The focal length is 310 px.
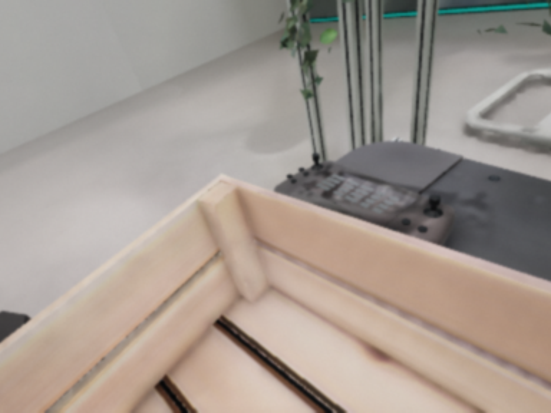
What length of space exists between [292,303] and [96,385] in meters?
0.176

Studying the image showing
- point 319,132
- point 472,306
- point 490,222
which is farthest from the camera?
point 319,132

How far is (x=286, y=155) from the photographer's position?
1.480 m

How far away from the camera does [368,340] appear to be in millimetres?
263

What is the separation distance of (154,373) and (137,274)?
10.4 centimetres

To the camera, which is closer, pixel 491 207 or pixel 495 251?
pixel 495 251

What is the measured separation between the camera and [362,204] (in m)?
0.361

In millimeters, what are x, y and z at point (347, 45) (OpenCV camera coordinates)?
(163, -372, 737)

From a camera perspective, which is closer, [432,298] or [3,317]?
[432,298]

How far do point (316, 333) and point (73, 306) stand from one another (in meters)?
0.194

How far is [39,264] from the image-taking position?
122.0 cm

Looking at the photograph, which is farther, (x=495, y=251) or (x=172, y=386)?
(x=495, y=251)

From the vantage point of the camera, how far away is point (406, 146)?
490mm

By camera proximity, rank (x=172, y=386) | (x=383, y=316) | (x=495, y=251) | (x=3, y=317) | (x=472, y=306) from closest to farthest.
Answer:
(x=472, y=306), (x=383, y=316), (x=172, y=386), (x=495, y=251), (x=3, y=317)

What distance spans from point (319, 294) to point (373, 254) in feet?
0.306

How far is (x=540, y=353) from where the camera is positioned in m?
0.159

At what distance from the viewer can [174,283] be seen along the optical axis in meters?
0.252

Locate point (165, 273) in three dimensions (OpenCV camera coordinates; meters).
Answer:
(-0.089, 0.054, 0.242)

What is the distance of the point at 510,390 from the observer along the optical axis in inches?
7.46

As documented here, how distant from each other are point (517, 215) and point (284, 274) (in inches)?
10.06

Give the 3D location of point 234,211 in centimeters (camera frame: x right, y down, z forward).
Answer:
(-3.5, 0.4, 25.5)

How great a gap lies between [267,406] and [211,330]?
0.289 ft

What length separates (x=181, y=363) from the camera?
0.279m
